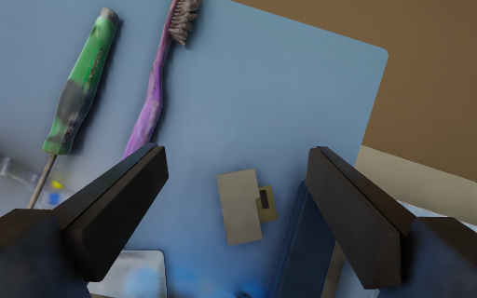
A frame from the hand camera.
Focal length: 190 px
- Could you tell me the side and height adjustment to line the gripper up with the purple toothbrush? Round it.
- 3 centimetres to the left, 6 centimetres up.
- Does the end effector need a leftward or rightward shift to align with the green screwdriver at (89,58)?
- Left.
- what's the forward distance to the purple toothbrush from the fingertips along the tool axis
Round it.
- 7 centimetres.
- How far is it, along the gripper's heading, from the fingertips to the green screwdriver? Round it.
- 6 centimetres.
